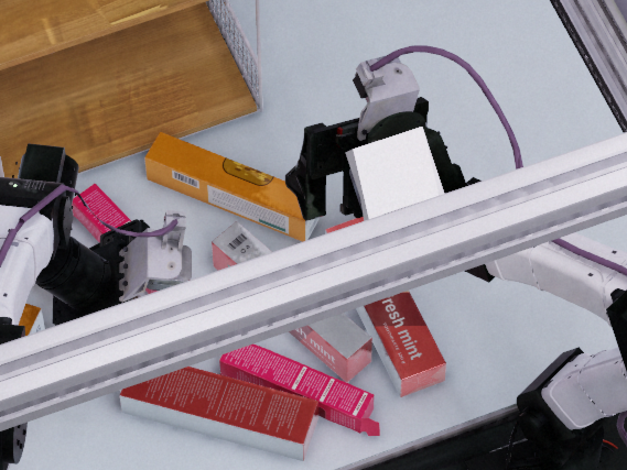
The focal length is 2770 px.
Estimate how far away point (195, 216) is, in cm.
298.4
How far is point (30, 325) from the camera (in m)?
2.87
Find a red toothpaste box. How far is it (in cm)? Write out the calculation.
Pixel: (200, 395)
Edge pixels: (210, 436), (227, 376)
Apparent span = sqrt((227 - 210)**2 + (436 - 376)**2) = 62 px
Real span ~ 6.5 cm
Depth = focal length * real span / apparent span = 2770 * 6.5 / 62 = 290.4 cm
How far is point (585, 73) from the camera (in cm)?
308.1
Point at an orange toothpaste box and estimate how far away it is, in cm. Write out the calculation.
Pixel: (249, 190)
Edge pixels: (147, 152), (318, 221)
Apparent span = sqrt((318 - 147)**2 + (221 - 152)**2) = 184 px
Real span ~ 19.8 cm
Depth = focal length * real span / apparent span = 2770 * 19.8 / 184 = 298.1 cm
